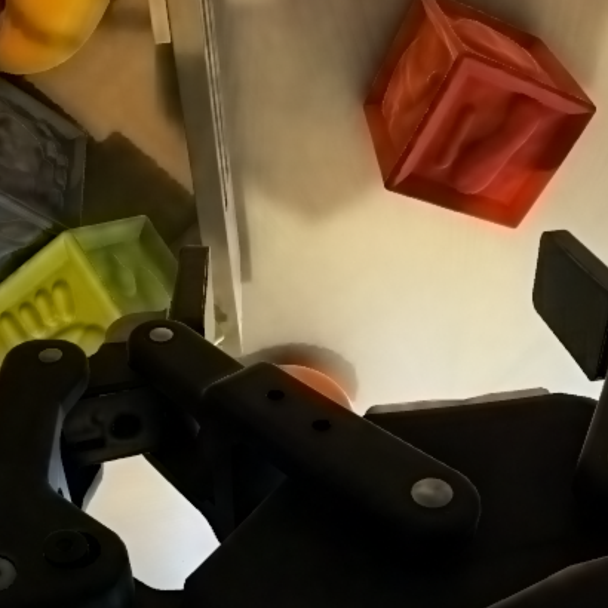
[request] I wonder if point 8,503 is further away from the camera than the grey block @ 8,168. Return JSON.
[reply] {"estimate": false}
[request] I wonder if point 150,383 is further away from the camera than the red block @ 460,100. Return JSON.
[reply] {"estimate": false}
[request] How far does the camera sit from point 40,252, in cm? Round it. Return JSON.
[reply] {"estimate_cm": 20}
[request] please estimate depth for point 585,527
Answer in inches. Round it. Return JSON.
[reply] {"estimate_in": 3}
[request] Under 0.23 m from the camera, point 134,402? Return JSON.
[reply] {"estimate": true}
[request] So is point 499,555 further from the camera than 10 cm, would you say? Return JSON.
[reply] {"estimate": false}
